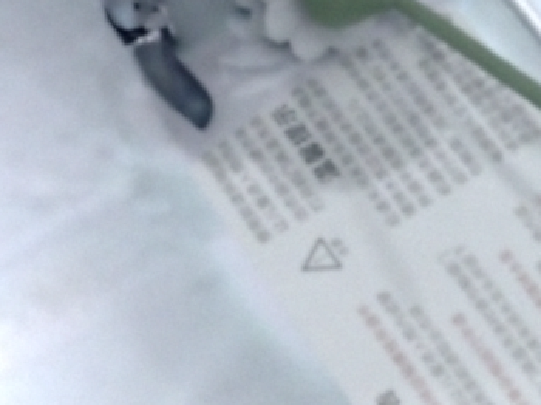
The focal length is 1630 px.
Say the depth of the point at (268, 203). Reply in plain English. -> Roughly 41.7 cm from the viewpoint.
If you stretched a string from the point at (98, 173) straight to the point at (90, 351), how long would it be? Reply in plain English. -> That's roughly 4.8 cm.
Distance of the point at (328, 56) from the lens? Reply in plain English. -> Approximately 43.5 cm.
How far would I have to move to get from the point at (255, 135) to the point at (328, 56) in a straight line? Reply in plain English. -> Around 3.1 cm, point to point.
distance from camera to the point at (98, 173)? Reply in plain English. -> Maybe 41.9 cm.
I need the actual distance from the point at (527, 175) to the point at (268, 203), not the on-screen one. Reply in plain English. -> 6.8 cm or so.
